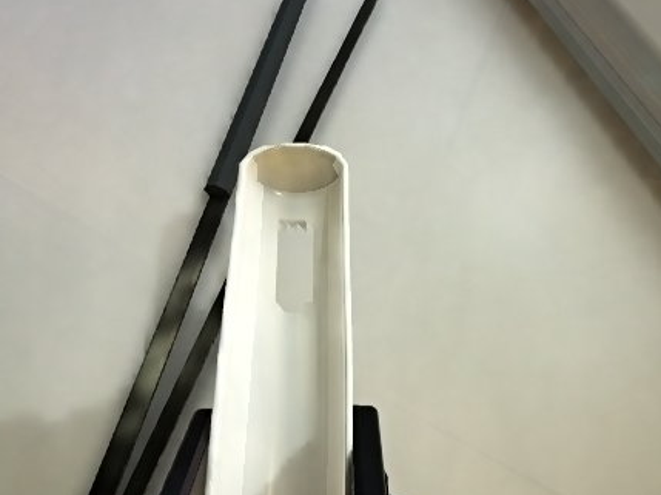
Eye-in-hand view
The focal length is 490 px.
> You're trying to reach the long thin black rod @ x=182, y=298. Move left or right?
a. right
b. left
b. left
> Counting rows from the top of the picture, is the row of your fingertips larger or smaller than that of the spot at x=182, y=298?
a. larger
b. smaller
a. larger
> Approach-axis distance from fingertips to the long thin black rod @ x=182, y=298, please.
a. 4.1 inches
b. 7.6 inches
a. 4.1 inches
